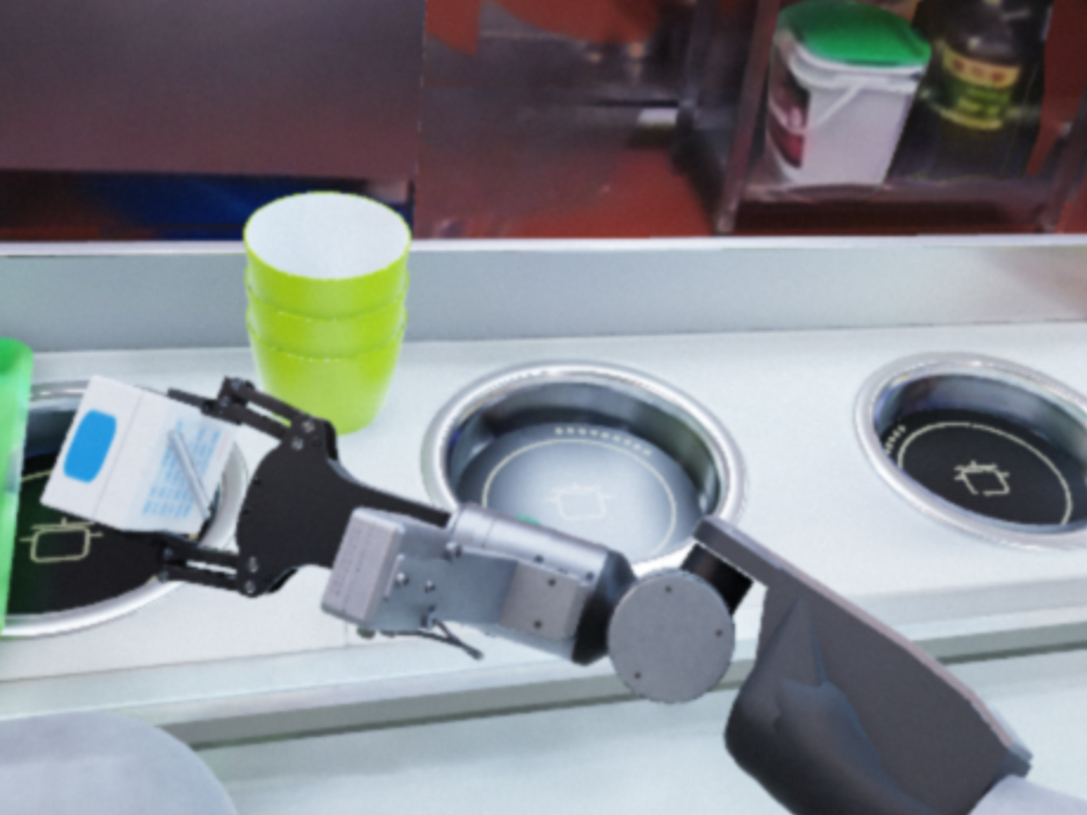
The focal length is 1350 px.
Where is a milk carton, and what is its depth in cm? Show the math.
Position in the image: (147, 468)
Edges: (117, 529), (163, 397)
Size in the image = sqrt((163 - 117)^2 + (529 - 397)^2) = 140 px
Actual size: about 6.2 cm
Distance from the camera = focal length * actual size / size in the image = 1350 * 6.2 / 140 = 59.8 cm
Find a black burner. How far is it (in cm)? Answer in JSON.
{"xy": [958, 424], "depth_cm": 116.2}
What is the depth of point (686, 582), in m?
0.628
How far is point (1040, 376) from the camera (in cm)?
116.5
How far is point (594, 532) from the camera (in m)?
0.983
